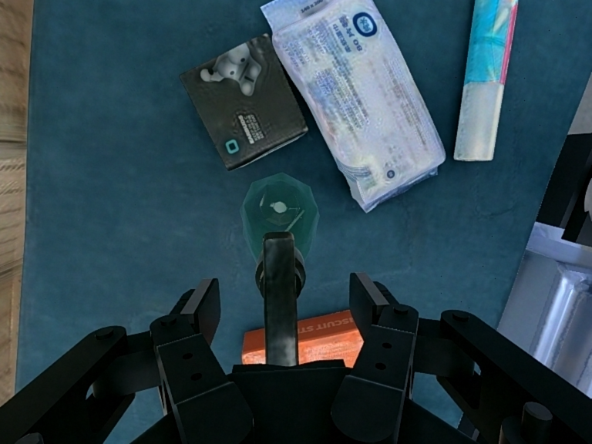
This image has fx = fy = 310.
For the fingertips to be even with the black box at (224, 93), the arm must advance 207 millimeters.
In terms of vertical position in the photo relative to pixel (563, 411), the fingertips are further up.
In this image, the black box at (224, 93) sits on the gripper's left.
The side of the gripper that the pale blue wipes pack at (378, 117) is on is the right.
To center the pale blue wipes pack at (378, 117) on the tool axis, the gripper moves 105 millimeters to the right and 106 millimeters up.
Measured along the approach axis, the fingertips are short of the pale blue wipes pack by 203 millimeters.
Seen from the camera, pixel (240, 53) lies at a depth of 318 millimeters.
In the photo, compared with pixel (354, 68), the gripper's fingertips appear lower.
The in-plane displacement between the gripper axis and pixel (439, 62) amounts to 206 millimeters to the right and 183 millimeters up.
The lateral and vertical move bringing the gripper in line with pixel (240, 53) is 40 millimeters to the left and 167 millimeters up.
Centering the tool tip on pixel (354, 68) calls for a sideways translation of 78 millimeters to the right.
